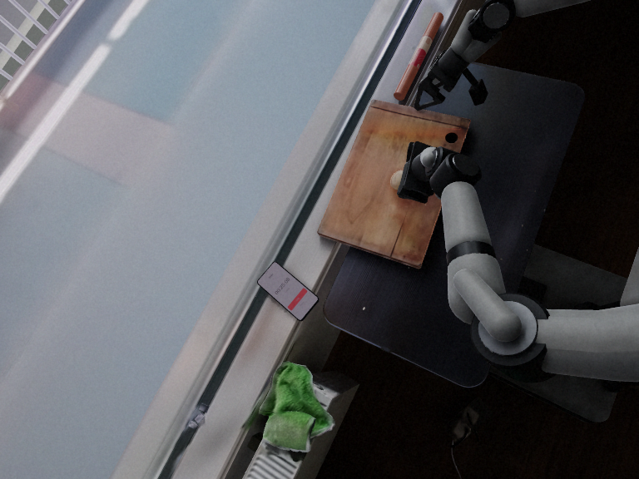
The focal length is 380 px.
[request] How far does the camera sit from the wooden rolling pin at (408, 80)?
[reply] 101.1 centimetres.
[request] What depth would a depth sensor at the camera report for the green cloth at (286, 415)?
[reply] 81.1 centimetres.
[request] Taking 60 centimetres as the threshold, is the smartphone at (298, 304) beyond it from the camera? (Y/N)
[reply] Y.
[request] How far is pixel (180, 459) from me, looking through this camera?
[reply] 85.5 centimetres.
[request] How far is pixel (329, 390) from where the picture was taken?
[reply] 91.9 centimetres.
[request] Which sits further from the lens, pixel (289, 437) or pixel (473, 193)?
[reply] Pixel (289, 437).
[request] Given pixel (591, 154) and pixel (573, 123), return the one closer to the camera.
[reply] Pixel (573, 123).
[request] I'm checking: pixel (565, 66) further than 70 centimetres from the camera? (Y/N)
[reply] Y.
